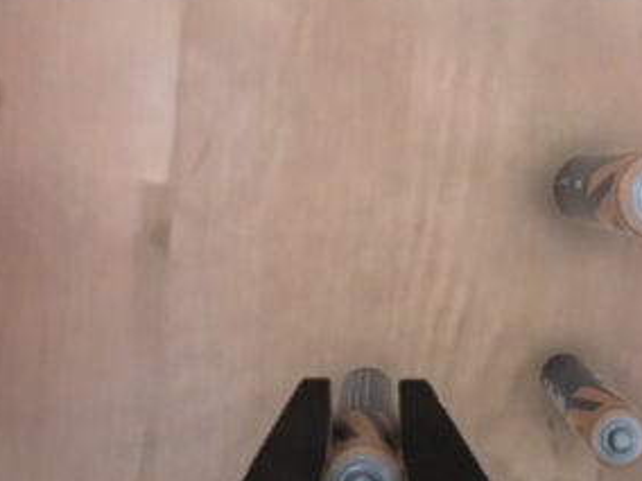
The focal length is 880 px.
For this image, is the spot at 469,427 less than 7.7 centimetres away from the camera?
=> No
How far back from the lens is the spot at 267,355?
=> Roughly 18.5 centimetres from the viewpoint.
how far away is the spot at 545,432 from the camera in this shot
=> Its depth is about 18.3 centimetres.
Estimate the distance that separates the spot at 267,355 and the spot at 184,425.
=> Around 2.3 centimetres.
